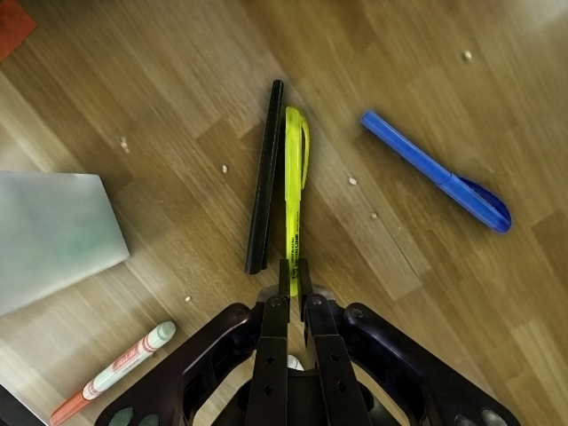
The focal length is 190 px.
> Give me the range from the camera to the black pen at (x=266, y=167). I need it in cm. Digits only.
13.1
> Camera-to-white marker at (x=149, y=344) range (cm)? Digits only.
14.8
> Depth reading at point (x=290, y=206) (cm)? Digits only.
13.5
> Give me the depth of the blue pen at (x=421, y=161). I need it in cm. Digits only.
13.2
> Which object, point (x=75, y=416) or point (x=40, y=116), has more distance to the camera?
point (x=75, y=416)
